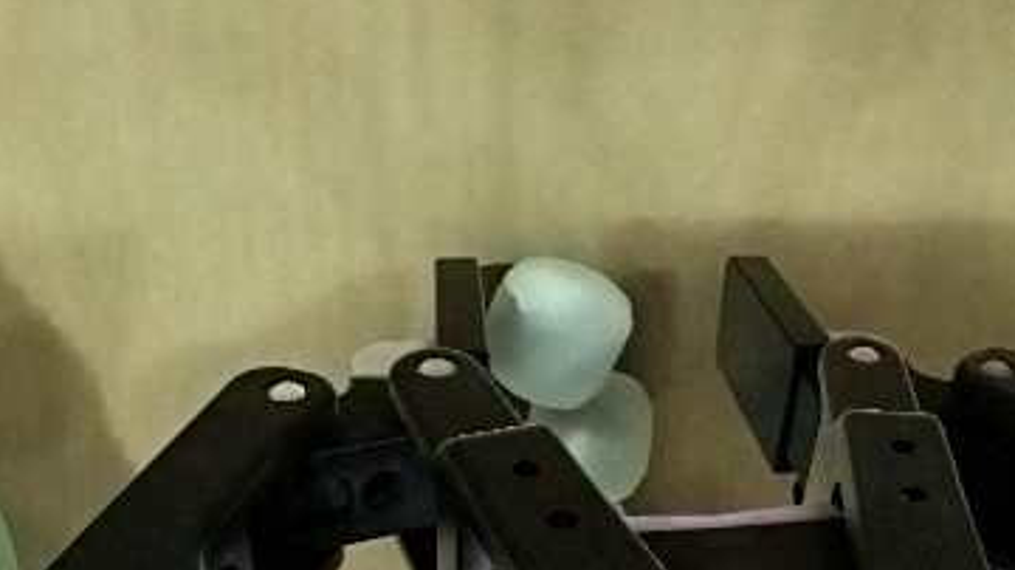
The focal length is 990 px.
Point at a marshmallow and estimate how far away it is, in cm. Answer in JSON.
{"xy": [556, 308], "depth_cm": 16.1}
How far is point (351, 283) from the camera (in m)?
0.181
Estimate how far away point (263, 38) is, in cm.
16.7
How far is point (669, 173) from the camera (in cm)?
17.7
